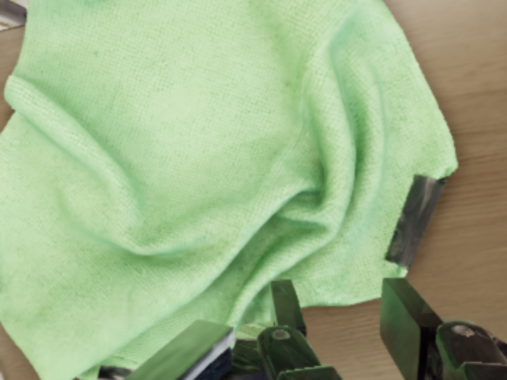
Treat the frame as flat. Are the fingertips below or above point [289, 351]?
above
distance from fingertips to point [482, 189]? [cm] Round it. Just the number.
15
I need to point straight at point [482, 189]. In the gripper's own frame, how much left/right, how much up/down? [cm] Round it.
right: 9, up: 2
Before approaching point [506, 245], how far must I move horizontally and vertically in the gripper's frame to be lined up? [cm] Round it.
right: 11, down: 1
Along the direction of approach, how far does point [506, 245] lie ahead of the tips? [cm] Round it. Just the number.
11
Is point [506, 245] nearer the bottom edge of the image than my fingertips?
no
